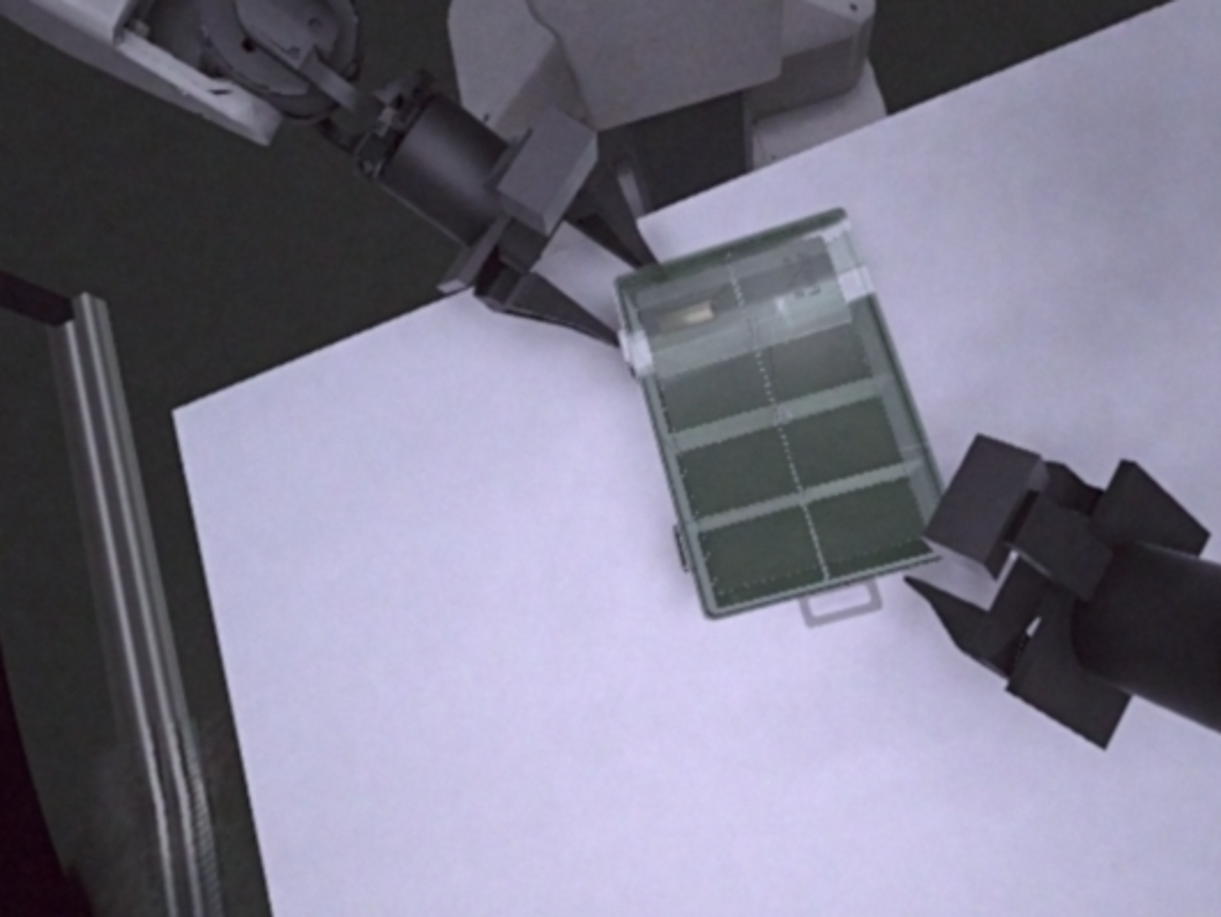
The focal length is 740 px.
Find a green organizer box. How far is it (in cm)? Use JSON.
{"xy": [784, 372], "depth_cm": 39.0}
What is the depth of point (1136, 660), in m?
0.262
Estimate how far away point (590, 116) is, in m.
0.606
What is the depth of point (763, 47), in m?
0.571
